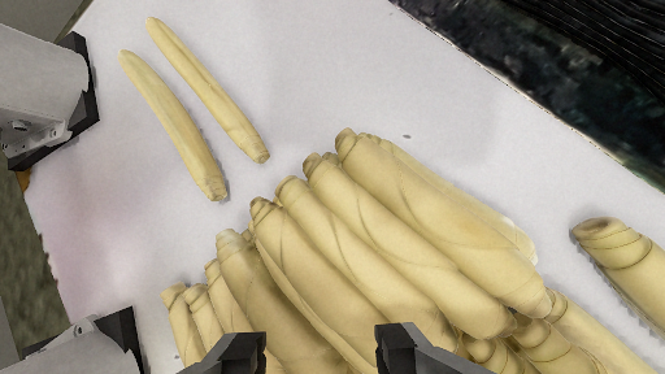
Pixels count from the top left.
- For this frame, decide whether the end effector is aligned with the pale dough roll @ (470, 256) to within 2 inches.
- no
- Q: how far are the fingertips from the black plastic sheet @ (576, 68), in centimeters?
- 28.5 centimeters
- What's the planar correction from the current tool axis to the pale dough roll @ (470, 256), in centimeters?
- 9.8 centimeters right, 2.3 centimeters up
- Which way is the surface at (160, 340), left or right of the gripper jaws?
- left
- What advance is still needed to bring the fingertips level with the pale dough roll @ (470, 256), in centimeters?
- 4.6 centimeters
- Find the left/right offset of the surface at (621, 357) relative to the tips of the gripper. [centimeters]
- 19.7 centimeters right
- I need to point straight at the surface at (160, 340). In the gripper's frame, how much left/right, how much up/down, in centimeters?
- 20.5 centimeters left, 10.8 centimeters down
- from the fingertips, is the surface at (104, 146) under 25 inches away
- yes
